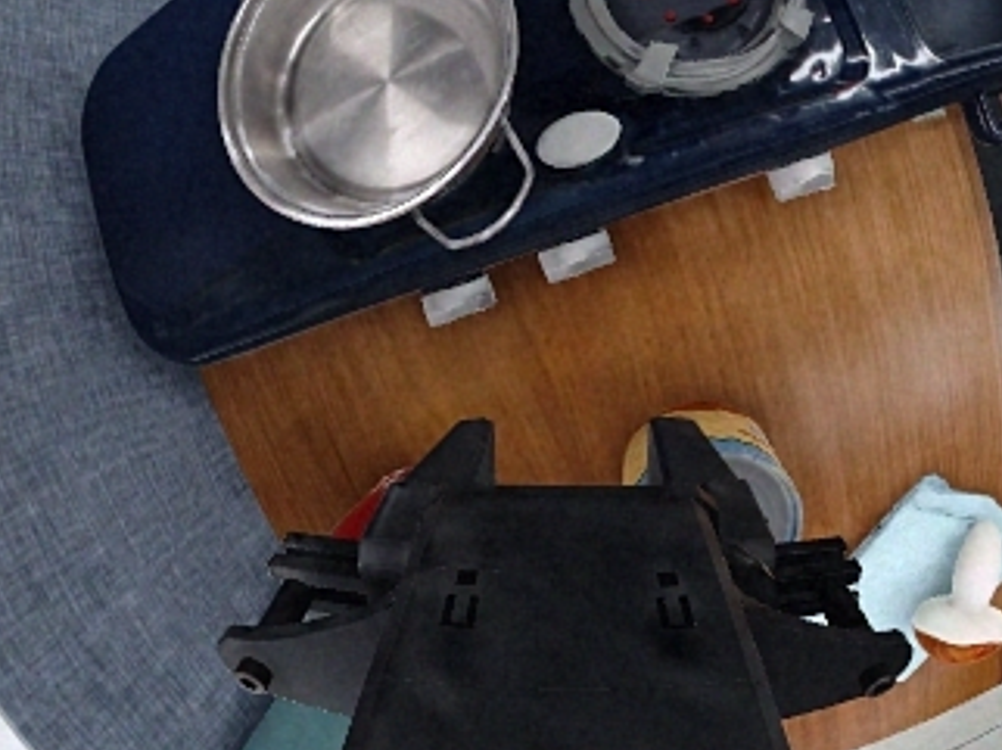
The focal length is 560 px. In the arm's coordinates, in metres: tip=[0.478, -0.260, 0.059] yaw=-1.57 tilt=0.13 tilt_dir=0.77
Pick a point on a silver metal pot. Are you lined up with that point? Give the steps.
Silver metal pot: at (387, 82)
Spot straight below the gripper: (593, 348)
Gap right in the picture ≈ -0.067 m
Gap up in the picture ≈ 0.102 m
Picture right, in the arm's axes = (cos(yaw), sin(yaw)) = (cos(-1.57), sin(-1.57)) = (0.001, -1.000)
Picture up, in the arm's axes = (-sin(yaw), cos(yaw)) = (1.000, 0.001)
Move = gap right × picture right + gap up × picture up = -0.067 × (0.001, -1.000) + 0.102 × (1.000, 0.001) = (0.102, 0.067) m
Target = tip + move = (0.478, -0.260) + (0.102, 0.067) = (0.580, -0.193) m
Length of the move = √(0.102² + 0.067²) = 0.122 m
Lined up (within 0.02 m)? 0.122 ≥ 0.02, so no
